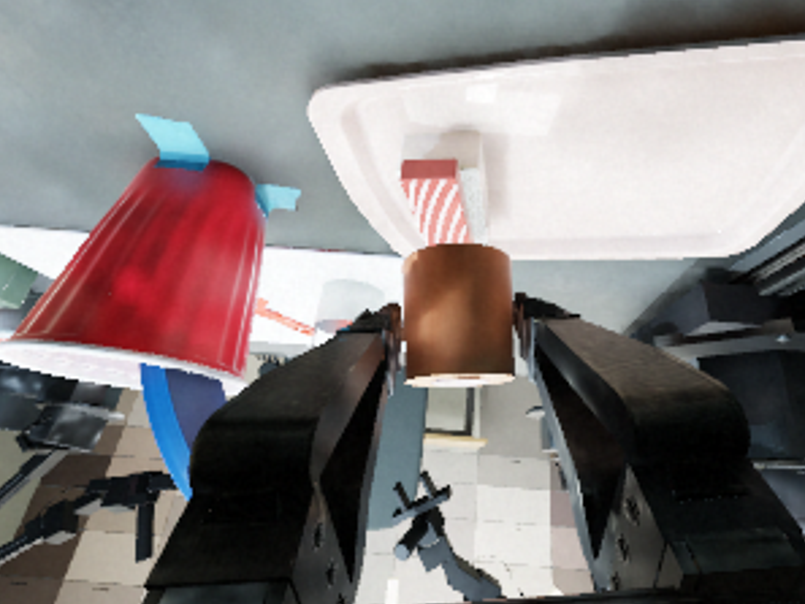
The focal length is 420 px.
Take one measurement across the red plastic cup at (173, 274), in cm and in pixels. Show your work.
Actual size ≈ 13.7 cm
Endpoints: (107, 384), (239, 168)
Apparent size = √((239 − 107)² + (384 − 168)²) = 253 px
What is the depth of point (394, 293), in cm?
37.0
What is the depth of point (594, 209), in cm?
23.8
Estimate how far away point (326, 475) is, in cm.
10.0
